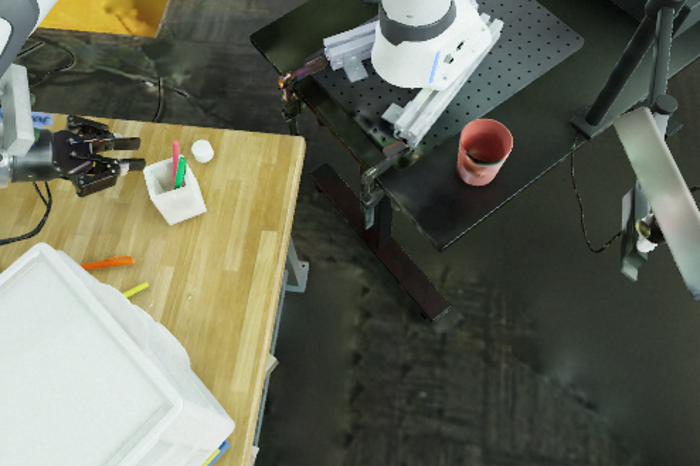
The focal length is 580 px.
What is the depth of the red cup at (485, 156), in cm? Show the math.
True span ~ 11.0 cm
Edge pixels: (485, 119), (485, 184)
Apparent span = 184 - 119 = 65 px
Depth = focal length * true span / apparent span = 580 * 11.0 / 65 = 98.2 cm
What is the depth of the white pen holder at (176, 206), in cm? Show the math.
True span ~ 11.1 cm
Edge pixels: (162, 161), (185, 219)
Apparent span = sqrt((185 - 162)**2 + (219 - 161)**2) = 62 px
Depth = focal length * true span / apparent span = 580 * 11.1 / 62 = 103.8 cm
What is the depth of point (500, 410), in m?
1.551
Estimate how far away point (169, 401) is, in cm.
58.7
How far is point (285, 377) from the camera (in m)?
1.620
